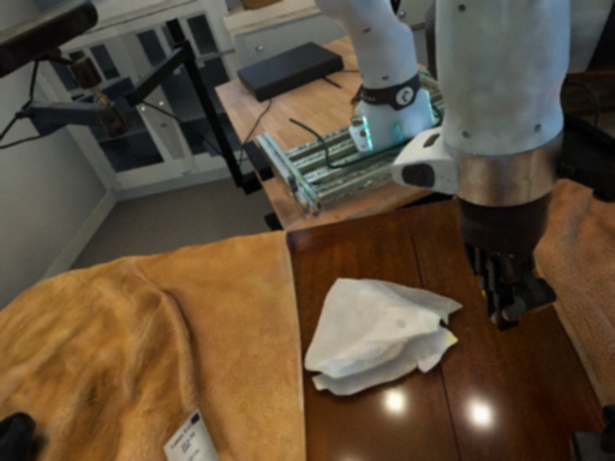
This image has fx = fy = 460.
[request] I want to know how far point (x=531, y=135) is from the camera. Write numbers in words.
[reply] three hundred twenty-four millimetres
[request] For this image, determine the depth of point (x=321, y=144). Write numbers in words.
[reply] one thousand ninety-seven millimetres
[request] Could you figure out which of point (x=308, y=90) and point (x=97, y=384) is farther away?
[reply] point (x=308, y=90)
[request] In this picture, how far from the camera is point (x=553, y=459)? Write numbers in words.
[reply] four hundred twenty-four millimetres
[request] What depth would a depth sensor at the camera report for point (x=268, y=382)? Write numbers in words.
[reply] five hundred sixty-nine millimetres
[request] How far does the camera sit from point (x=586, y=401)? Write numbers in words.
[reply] four hundred fifty-six millimetres
